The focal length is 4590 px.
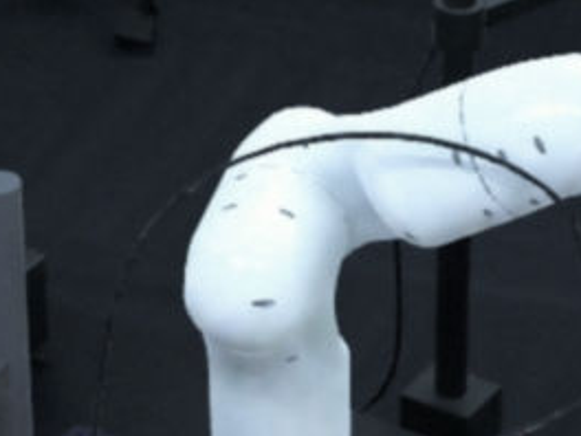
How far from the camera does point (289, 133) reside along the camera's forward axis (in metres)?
3.521

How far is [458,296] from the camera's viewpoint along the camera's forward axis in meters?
3.934

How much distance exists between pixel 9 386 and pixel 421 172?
34.7 centimetres

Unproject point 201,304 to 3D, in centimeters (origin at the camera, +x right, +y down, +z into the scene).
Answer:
(-6.7, 6.5, 342.4)

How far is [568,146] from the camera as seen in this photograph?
3.366m

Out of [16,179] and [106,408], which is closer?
[16,179]

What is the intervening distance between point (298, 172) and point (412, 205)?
115mm

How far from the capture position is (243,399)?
354.0cm

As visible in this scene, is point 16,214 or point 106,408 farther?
point 106,408

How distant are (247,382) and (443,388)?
494 millimetres

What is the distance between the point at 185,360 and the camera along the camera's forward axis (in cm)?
408.4

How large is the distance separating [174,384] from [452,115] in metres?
0.723

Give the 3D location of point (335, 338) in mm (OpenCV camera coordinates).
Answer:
(35, 92, 3513)

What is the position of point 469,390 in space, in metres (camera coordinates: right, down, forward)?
(0.156, 0.151, 4.001)

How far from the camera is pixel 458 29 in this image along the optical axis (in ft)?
12.416

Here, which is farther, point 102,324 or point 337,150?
point 102,324

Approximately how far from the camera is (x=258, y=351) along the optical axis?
3445 millimetres

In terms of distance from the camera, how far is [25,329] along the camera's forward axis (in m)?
3.418

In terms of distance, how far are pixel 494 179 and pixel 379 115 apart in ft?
0.384

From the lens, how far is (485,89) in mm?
3398

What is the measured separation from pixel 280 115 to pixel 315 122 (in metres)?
0.071
